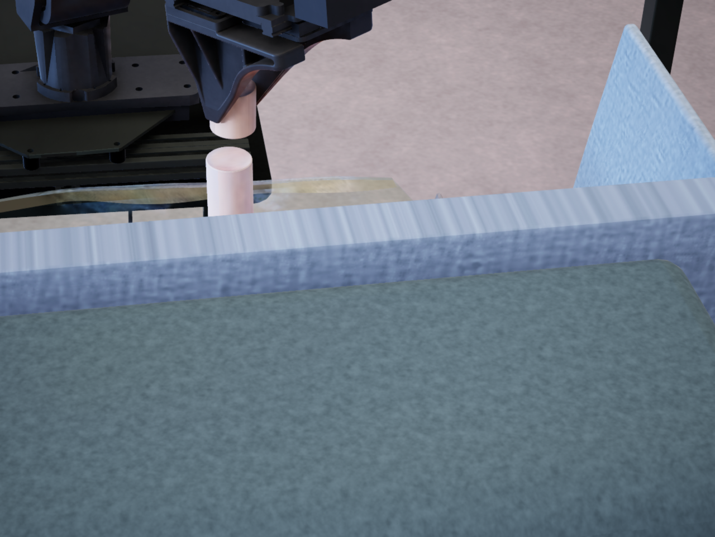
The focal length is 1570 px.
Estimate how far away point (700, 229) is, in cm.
70.8
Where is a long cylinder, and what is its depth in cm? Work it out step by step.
Location: (225, 168)
Edges: (206, 182), (253, 180)
Size in pixels = √((253 − 206)² + (182 − 180)²) = 47 px
True size ≈ 3.0 cm
Depth = focal length × true size / size in pixels = 1570 × 3.0 / 47 = 100.2 cm
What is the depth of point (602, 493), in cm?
58.5
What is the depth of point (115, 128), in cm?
128.5
